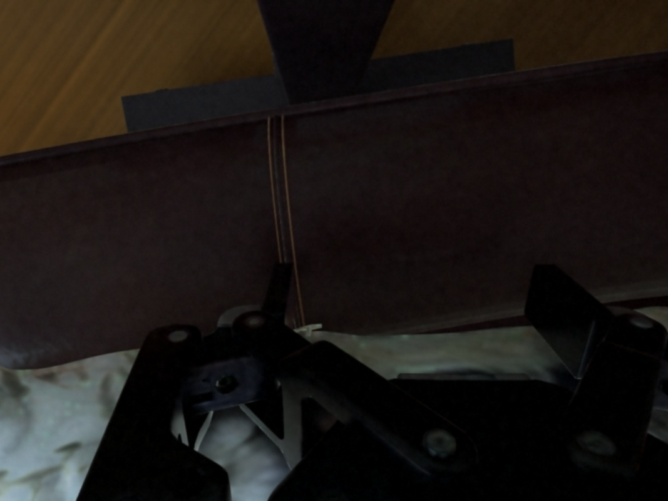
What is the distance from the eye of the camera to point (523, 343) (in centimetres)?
16.0

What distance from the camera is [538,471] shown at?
0.251ft

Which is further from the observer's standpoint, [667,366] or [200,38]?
[200,38]

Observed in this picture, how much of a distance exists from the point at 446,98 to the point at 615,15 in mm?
863

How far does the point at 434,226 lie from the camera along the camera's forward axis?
18.5 centimetres

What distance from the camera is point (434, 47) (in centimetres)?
81.8

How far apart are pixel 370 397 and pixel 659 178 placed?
0.17 meters

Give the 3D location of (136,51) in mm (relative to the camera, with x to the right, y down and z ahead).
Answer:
(-365, -367, 798)

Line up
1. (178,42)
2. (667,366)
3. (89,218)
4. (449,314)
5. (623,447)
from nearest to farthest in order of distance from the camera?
(623,447)
(667,366)
(89,218)
(449,314)
(178,42)

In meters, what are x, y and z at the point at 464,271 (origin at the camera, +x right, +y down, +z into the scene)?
(0.056, 0.009, 0.190)

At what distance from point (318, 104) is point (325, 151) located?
2.6cm

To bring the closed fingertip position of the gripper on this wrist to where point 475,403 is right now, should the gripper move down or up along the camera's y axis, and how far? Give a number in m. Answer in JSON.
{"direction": "down", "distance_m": 0.023}

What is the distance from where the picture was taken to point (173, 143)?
0.19 metres

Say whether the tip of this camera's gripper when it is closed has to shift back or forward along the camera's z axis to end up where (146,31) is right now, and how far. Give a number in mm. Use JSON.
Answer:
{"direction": "forward", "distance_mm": 620}

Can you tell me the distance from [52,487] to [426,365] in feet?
0.36

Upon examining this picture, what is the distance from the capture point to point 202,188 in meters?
0.18

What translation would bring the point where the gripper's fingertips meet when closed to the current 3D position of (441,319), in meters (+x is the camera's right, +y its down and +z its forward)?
(0.022, 0.023, 0.031)

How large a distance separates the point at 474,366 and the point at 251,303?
0.303 ft

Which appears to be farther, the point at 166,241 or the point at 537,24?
the point at 537,24

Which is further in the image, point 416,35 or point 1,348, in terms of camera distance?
point 416,35

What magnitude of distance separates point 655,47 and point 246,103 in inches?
29.63

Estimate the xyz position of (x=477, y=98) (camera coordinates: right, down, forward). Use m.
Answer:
(0.061, -0.065, 0.190)

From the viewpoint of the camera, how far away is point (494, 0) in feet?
2.66

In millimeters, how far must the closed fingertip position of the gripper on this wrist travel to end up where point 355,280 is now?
24

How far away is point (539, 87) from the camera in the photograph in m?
0.19

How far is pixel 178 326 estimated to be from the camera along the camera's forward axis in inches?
4.36

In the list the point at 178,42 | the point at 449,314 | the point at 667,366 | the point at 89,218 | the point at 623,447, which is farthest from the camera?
the point at 178,42
